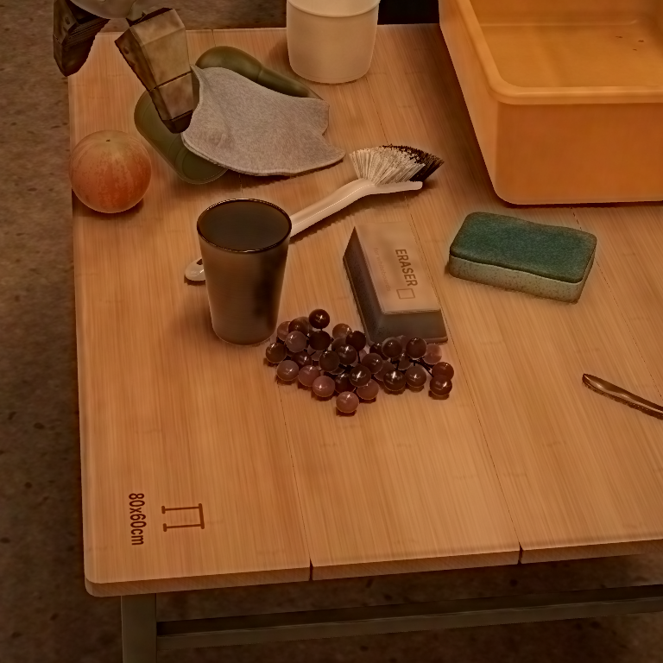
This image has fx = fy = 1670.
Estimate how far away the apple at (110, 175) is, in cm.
145.1
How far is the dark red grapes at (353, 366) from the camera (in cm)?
131.0
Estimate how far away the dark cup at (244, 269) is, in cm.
131.8
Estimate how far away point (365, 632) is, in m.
1.256
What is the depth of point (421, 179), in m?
1.505
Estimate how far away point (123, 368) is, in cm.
129.7
